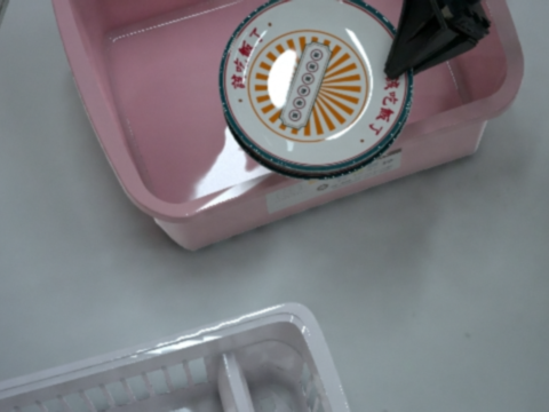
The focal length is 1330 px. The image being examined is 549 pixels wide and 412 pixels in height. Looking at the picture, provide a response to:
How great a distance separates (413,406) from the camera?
1336 millimetres

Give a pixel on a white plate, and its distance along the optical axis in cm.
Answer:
[325,84], 123.3 cm

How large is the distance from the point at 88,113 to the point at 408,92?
31.5 centimetres

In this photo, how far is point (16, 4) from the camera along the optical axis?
151.4 cm

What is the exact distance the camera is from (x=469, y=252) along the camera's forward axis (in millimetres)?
1395

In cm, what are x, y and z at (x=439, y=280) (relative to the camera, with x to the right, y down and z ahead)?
(17.2, 7.8, 138.4)

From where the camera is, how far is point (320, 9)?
1249 millimetres

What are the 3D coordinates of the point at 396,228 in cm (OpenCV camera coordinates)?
(12.9, 2.4, 140.6)

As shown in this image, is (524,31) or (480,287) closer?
(480,287)

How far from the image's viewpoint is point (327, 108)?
1.226 m

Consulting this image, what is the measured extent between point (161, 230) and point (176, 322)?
0.335ft

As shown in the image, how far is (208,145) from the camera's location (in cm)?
144.0

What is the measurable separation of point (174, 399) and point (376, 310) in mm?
226

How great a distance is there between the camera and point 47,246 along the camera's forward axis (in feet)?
4.614

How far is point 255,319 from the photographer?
123.3cm

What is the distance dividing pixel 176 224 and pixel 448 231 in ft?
0.954

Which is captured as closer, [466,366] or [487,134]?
[466,366]

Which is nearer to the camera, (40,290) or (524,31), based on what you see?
(40,290)
